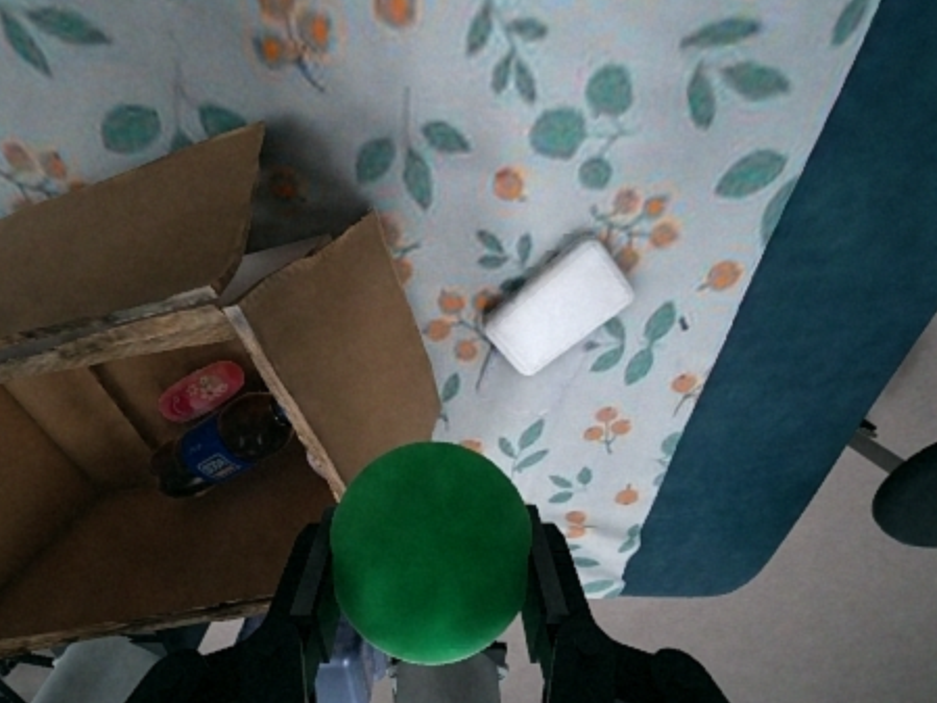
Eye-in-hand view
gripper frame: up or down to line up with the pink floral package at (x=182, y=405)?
down
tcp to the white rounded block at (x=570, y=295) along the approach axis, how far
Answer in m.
0.209 metres
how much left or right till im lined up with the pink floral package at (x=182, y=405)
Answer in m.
0.212 metres to the left
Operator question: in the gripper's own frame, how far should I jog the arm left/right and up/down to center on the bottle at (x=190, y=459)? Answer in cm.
20.5 centimetres to the left / 11.1 centimetres down
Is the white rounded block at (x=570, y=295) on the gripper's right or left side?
right
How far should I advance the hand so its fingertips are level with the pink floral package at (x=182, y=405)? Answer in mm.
190 millimetres
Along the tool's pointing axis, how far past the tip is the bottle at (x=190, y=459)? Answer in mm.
168 millimetres
